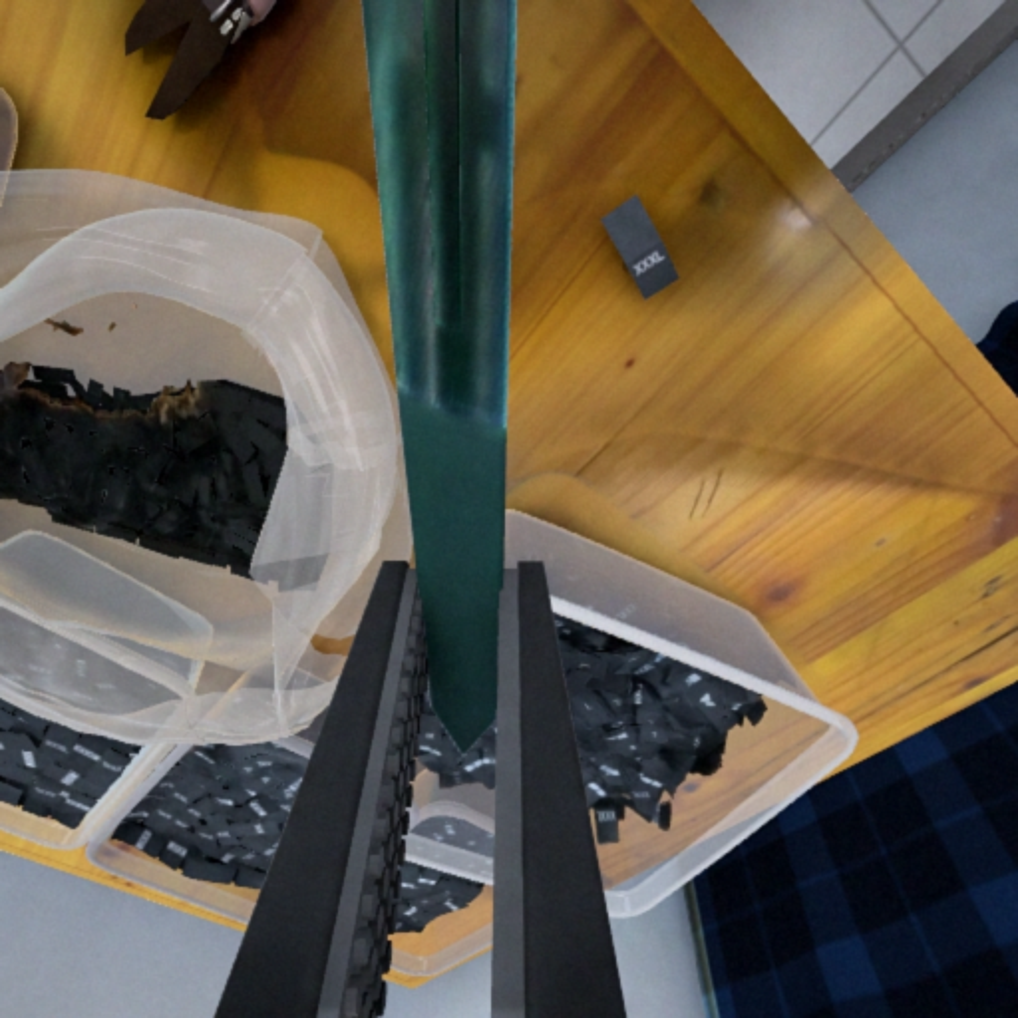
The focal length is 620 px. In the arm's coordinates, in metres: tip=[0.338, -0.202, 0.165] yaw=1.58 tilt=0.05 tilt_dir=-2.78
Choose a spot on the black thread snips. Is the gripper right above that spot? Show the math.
Black thread snips: at (205, 36)
Going straight down, the gripper lands at: (495, 349)
Offset right in the picture ≈ -0.081 m
Offset up in the picture ≈ 0.095 m
Picture right, in the arm's axes = (cos(yaw), sin(yaw)) = (cos(1.58), sin(1.58)) = (-0.009, 1.000)
Picture up, in the arm's axes = (-sin(yaw), cos(yaw)) = (-1.000, -0.009)
Move = offset right · picture right + offset up · picture up = -0.081 · (-0.009, 1.000) + 0.095 · (-1.000, -0.009) = (-0.094, -0.082) m
Target = tip + move = (0.338, -0.202) + (-0.094, -0.082) = (0.244, -0.284) m
Length of the move = √((-0.094)² + (-0.082)²) = 0.125 m
Lined up (within 0.02 m)? 0.125 ≥ 0.02, so no
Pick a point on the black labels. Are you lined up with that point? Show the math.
Black labels: at (613, 804)
Going straight down, the gripper lands at: (495, 349)
Offset right in the picture ≈ 0.063 m
Offset up in the picture ≈ -0.243 m
Picture right, in the arm's axes = (cos(yaw), sin(yaw)) = (cos(1.58), sin(1.58)) = (-0.009, 1.000)
Picture up, in the arm's axes = (-sin(yaw), cos(yaw)) = (-1.000, -0.009)
Move = offset right · picture right + offset up · picture up = 0.063 · (-0.009, 1.000) + (-0.243) · (-1.000, -0.009) = (0.242, 0.065) m
Target = tip + move = (0.338, -0.202) + (0.242, 0.065) = (0.580, -0.137) m
Length of the move = √(0.242² + 0.065²) = 0.251 m
Lined up (within 0.02 m)? 0.251 ≥ 0.02, so no
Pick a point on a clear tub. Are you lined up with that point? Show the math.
Clear tub: at (694, 637)
Going straight down, the gripper lands at: (495, 349)
Offset right in the picture ≈ 0.078 m
Offset up in the picture ≈ -0.096 m
Picture right, in the arm's axes = (cos(yaw), sin(yaw)) = (cos(1.58), sin(1.58)) = (-0.009, 1.000)
Picture up, in the arm's axes = (-sin(yaw), cos(yaw)) = (-1.000, -0.009)
Move = offset right · picture right + offset up · picture up = 0.078 · (-0.009, 1.000) + (-0.096) · (-1.000, -0.009) = (0.095, 0.079) m
Target = tip + move = (0.338, -0.202) + (0.095, 0.079) = (0.433, -0.123) m
Length of the move = √(0.095² + 0.079²) = 0.124 m
Lined up (within 0.02 m)? 0.124 ≥ 0.02, so no
